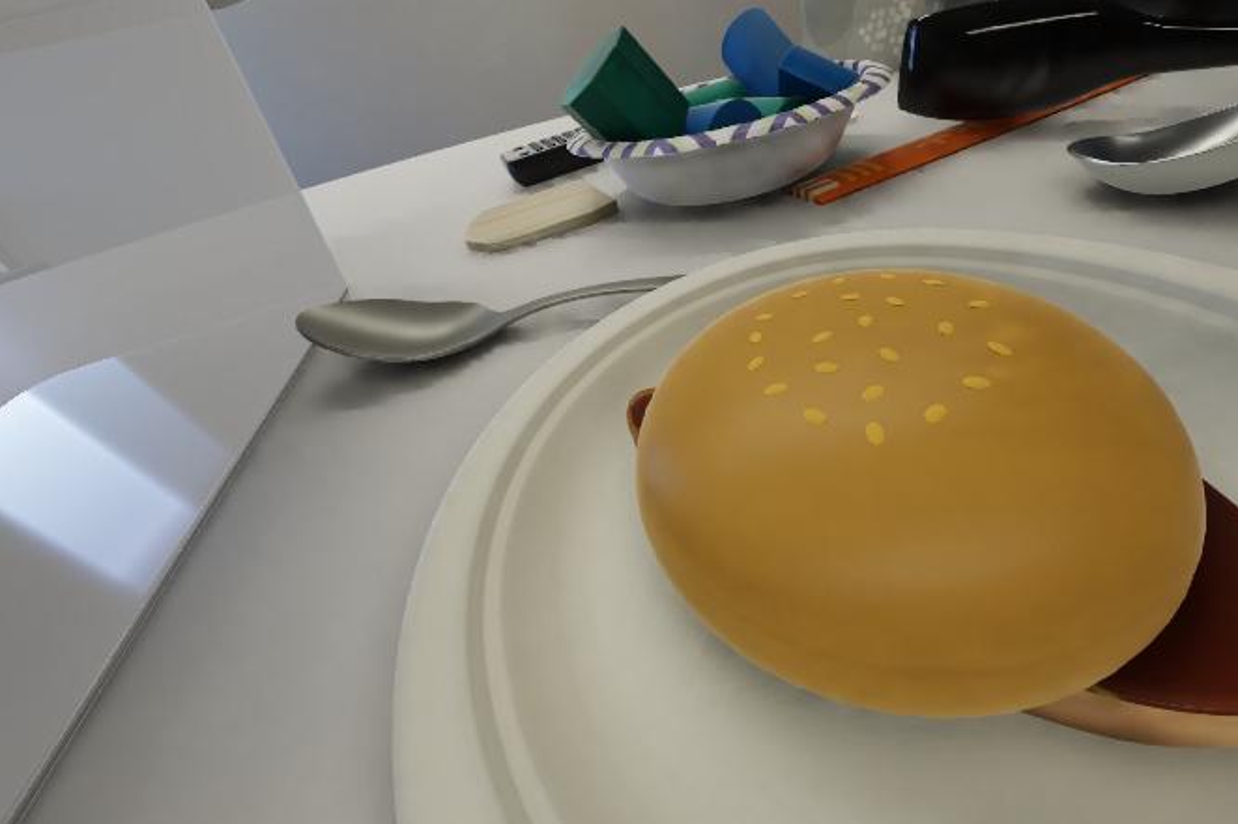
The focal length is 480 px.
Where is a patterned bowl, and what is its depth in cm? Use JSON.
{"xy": [649, 176], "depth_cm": 20.4}
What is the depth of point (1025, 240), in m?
0.109
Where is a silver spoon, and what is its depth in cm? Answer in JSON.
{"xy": [378, 322], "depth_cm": 16.6}
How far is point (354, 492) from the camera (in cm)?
11.5
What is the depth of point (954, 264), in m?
0.114
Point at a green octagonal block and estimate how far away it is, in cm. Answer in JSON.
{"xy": [616, 109], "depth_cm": 18.8}
